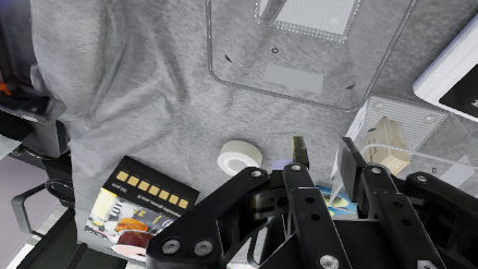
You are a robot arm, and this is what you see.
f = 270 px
* **tip-to-pixel x=407, y=56 offset:** right: 8 cm / up: 5 cm / forward: 8 cm
* **axial distance tip to pixel x=56, y=80:** 13 cm
* **pixel x=149, y=184 camera depth:** 41 cm
* **horizontal and vertical fingertip correction for pixel x=56, y=80:** left: 27 cm / up: 2 cm
* **sideways offset of pixel x=149, y=184 from fingertips:** left: 22 cm
